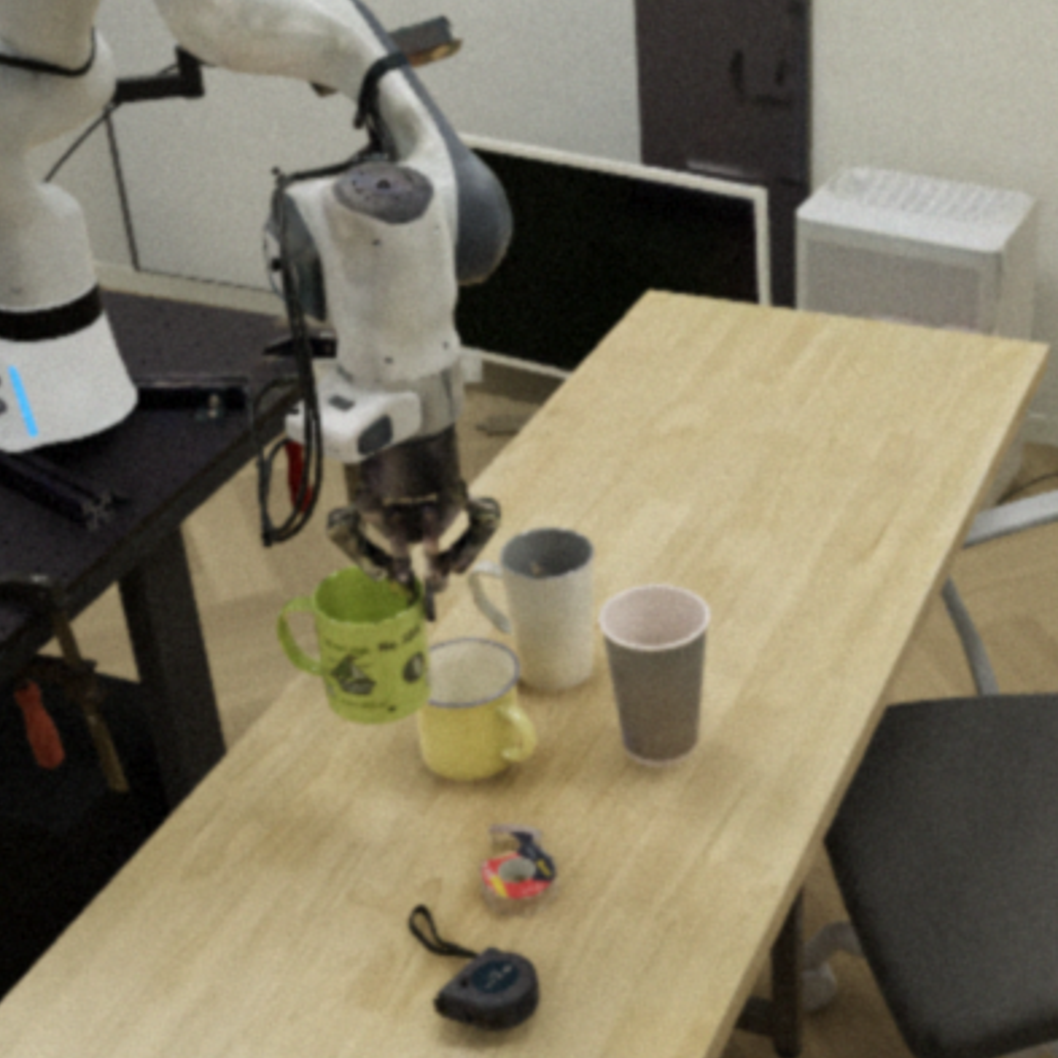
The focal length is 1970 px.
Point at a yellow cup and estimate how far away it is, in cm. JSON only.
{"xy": [472, 714], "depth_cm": 163.1}
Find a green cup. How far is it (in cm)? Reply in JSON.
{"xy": [391, 682], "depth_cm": 150.7}
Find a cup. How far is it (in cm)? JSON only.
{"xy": [561, 596], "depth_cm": 171.5}
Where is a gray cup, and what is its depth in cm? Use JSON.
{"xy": [674, 620], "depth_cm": 168.1}
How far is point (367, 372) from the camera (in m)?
1.37
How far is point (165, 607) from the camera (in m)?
2.05
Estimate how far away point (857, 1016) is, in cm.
233.0
